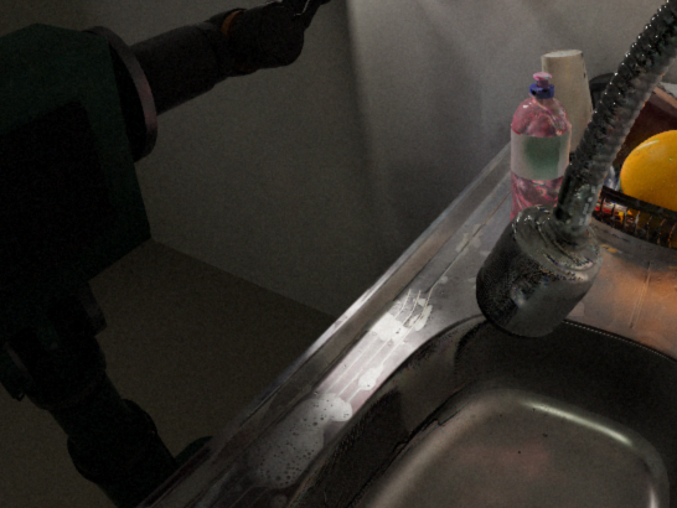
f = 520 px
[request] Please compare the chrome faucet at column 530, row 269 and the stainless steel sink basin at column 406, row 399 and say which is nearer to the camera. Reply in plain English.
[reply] It's the chrome faucet.
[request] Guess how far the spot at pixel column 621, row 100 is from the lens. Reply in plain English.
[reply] About 15.6 centimetres from the camera.
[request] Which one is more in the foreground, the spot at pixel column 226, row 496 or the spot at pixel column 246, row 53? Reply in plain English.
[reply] The nearer one is the spot at pixel column 226, row 496.
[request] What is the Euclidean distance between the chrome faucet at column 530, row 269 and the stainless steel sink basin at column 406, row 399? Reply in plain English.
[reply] ~32.6 centimetres
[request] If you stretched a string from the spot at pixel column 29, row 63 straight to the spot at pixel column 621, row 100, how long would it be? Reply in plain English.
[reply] I'd say 44.3 centimetres.
